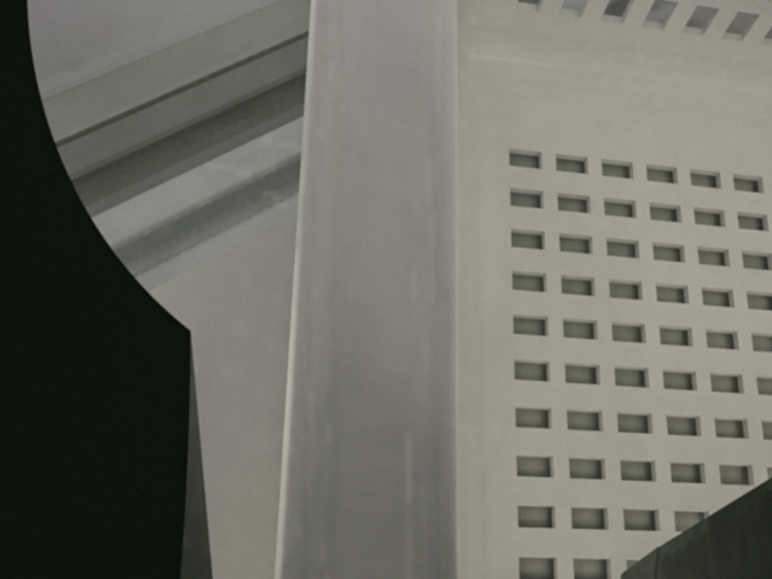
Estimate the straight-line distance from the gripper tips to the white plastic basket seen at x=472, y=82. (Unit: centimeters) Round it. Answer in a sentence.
The straight-line distance between the gripper tips and the white plastic basket seen at x=472, y=82 is 15 centimeters.
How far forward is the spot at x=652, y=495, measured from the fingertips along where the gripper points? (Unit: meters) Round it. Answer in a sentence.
The gripper's remaining advance to be level with the spot at x=652, y=495 is 0.08 meters.
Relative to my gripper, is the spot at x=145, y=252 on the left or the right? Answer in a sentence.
Aligning the TCP with the spot at x=145, y=252 requires a shift to the left.
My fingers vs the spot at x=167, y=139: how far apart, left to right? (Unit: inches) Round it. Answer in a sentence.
For the fingers to line up with the spot at x=167, y=139, the hand should shift 3 inches left.
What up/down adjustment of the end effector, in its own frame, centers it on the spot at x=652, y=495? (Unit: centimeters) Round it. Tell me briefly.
Move the gripper 4 centimeters down.
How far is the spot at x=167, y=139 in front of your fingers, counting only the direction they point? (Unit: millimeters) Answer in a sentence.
The forward distance from the fingertips along the approach axis to the spot at x=167, y=139 is 161 millimeters.
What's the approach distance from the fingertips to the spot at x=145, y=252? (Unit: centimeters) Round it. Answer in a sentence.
Counting only the direction the gripper points, the spot at x=145, y=252 is ahead of the jaw tips by 13 centimeters.
